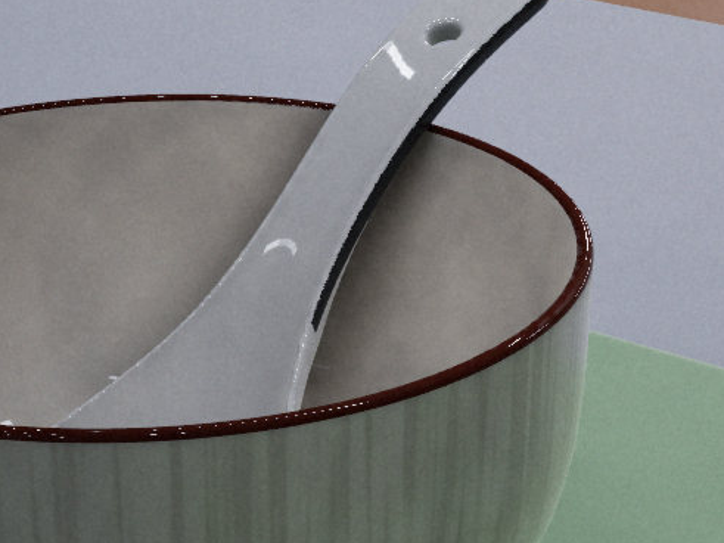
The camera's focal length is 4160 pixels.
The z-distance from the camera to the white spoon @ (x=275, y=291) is 565 millimetres.
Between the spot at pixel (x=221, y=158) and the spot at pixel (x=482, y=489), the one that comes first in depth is the spot at pixel (x=482, y=489).
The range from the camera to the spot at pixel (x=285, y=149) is 586 millimetres.
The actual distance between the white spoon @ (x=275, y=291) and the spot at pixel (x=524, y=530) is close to 62 millimetres.
